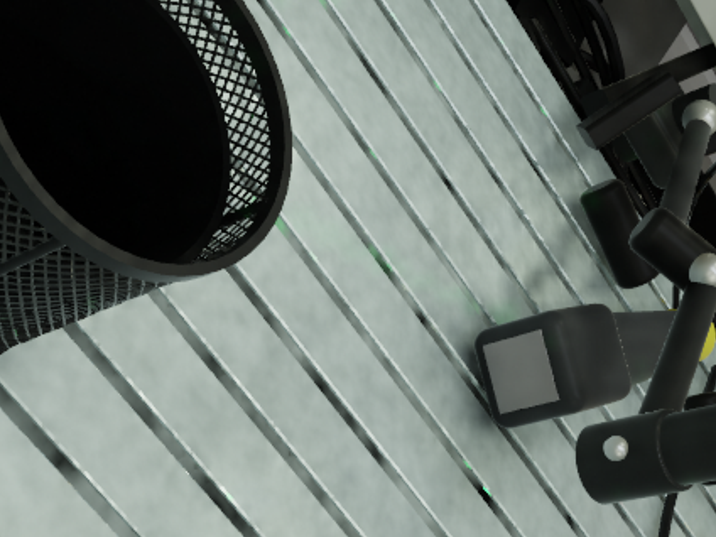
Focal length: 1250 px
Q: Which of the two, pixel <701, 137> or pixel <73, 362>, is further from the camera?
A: pixel <701, 137>
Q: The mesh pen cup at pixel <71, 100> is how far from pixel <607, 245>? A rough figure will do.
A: 32 centimetres
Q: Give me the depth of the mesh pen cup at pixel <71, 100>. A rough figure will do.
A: 33 centimetres
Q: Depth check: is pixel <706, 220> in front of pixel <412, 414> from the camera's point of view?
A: no
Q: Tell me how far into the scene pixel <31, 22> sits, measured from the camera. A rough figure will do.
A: 30 centimetres
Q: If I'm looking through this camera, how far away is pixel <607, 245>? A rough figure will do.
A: 58 centimetres
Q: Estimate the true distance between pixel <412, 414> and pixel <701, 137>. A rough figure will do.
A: 20 centimetres
